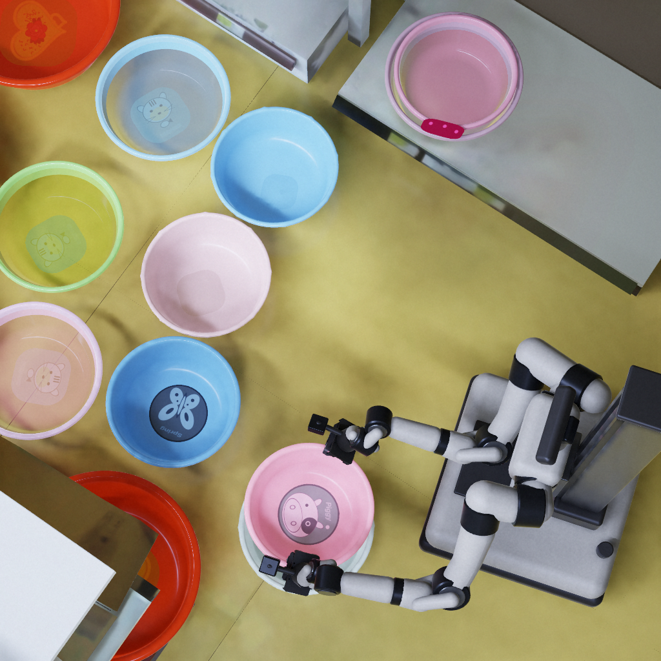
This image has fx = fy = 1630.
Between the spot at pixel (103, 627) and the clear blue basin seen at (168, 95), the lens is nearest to the spot at pixel (103, 627).
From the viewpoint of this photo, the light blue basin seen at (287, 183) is 456 cm away.
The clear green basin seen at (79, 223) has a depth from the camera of 452 cm.
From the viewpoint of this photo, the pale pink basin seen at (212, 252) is 450 cm away.
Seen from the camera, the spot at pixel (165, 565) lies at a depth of 416 cm.
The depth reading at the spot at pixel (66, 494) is 380 cm.
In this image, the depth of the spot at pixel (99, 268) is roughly 436 cm.
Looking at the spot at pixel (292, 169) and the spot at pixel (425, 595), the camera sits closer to the spot at pixel (425, 595).
